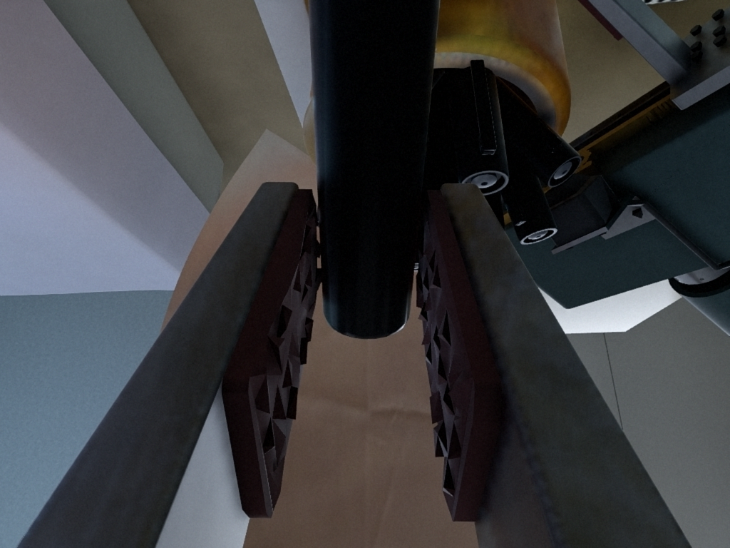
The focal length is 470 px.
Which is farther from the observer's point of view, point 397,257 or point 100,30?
point 100,30

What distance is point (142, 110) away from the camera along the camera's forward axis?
1.11 m

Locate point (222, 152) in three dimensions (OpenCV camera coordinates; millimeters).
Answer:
(-489, -417, 1623)

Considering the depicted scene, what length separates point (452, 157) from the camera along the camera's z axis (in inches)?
7.20

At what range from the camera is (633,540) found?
2.4 centimetres

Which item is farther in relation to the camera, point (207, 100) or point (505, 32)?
point (207, 100)

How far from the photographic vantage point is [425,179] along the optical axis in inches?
7.38

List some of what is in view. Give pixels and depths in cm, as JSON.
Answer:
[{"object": "black cylinder", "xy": [384, 68], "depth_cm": 5.1}]

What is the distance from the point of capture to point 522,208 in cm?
17.1

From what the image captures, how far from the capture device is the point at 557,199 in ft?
0.66

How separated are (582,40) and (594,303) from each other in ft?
1.84

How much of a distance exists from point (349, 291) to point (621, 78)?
30.9cm

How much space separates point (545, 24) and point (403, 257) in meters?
0.12

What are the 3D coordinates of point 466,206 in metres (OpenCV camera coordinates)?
(0.013, -0.009, 0.060)

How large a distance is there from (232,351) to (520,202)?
0.507 feet

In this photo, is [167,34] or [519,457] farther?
[167,34]

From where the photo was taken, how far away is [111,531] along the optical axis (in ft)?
0.08

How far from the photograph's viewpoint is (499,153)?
0.13m
